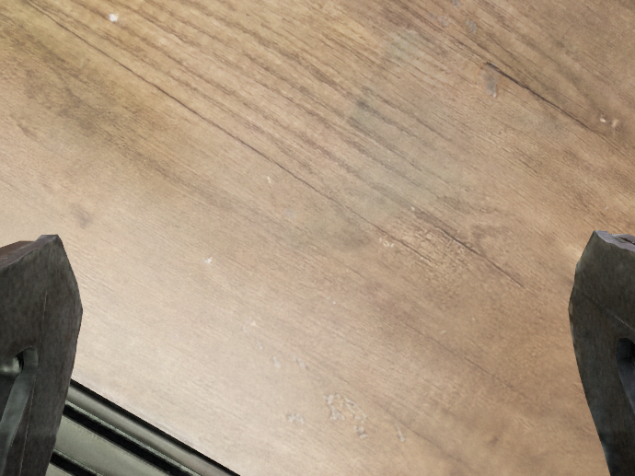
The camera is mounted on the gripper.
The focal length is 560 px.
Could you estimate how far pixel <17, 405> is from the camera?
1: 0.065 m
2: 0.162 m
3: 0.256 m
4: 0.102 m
1
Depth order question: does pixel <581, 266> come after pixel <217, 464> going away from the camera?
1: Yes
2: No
2
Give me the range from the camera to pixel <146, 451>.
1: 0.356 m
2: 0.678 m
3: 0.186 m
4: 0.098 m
1
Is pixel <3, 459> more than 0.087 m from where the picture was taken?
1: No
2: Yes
1
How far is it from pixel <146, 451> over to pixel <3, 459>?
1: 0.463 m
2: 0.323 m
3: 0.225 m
2
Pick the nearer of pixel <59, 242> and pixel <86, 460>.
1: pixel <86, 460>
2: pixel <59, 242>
2
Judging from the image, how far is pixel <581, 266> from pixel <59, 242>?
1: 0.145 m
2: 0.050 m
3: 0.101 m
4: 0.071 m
4
